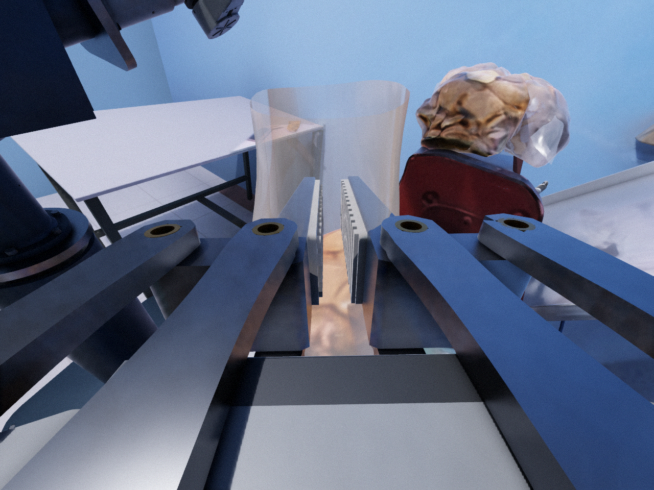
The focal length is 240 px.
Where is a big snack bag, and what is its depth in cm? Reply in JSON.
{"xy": [484, 129], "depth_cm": 31.5}
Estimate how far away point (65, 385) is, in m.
0.72
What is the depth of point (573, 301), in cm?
3.3
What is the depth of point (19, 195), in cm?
32.9
